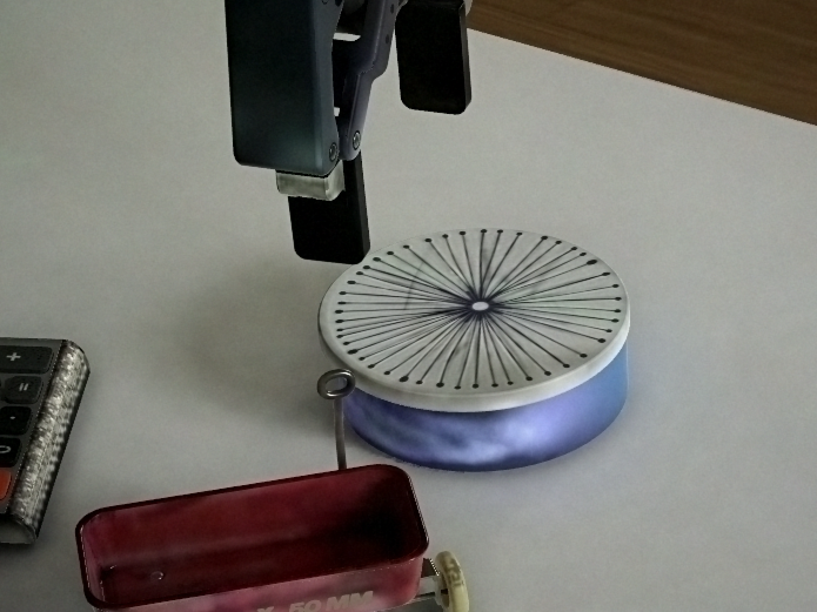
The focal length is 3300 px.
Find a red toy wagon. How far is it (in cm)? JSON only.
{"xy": [316, 538], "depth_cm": 99.5}
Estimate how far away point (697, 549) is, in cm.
101.9
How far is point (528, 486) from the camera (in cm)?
105.2
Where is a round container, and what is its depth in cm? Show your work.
Position in the image: (516, 321)
Edge pixels: (317, 320), (630, 320)
Size in the image = 630 - 317 = 313 px
Actual size ≈ 10.2 cm
Distance from the camera = focal length * actual size / size in the image = 3300 * 10.2 / 313 = 107.5 cm
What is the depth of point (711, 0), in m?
2.93
